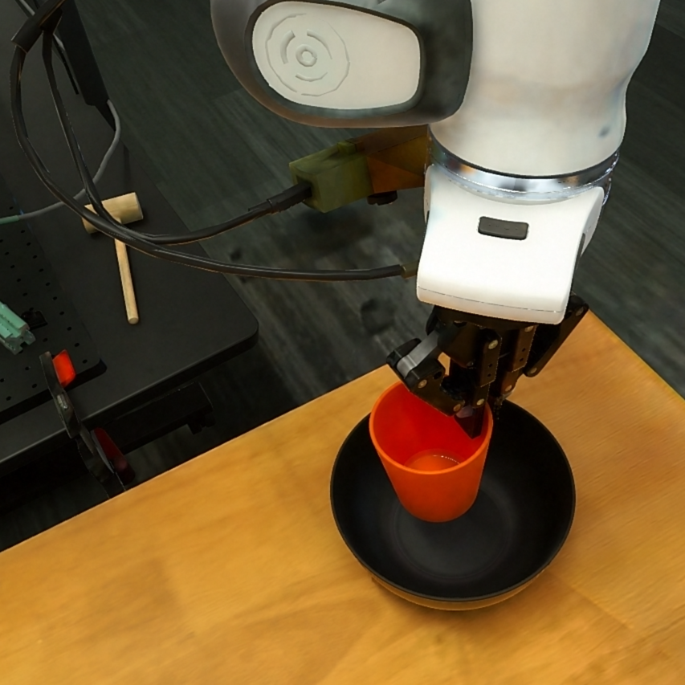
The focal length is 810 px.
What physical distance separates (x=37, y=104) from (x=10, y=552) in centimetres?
69.8

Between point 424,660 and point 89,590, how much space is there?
0.259 meters

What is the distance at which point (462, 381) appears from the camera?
501mm

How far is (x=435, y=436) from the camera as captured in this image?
57.8 cm

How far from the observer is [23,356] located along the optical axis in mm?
785

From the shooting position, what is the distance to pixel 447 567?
0.599 meters

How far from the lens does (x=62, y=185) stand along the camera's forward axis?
982mm

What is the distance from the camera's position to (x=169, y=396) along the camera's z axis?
1582mm

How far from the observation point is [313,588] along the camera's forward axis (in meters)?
0.604

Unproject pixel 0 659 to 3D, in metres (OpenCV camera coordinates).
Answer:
(-0.251, 0.233, 0.592)

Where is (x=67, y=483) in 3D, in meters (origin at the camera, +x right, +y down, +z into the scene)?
(-0.514, 0.262, 1.503)

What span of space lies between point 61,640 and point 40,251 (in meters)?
0.448

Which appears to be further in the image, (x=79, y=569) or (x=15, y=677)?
(x=79, y=569)

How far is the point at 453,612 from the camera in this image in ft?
1.911

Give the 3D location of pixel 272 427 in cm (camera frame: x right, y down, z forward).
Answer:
(-6.1, 7.4, 70.2)

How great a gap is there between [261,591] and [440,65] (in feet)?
1.406

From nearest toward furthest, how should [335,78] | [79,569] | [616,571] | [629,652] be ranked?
[335,78]
[629,652]
[616,571]
[79,569]

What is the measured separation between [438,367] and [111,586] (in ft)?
1.101

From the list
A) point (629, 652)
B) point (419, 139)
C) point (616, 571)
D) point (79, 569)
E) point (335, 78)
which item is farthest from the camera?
point (79, 569)

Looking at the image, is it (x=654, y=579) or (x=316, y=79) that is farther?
(x=654, y=579)

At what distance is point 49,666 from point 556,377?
0.464 m

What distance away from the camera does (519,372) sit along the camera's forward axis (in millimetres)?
512

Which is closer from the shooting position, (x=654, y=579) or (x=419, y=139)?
(x=419, y=139)
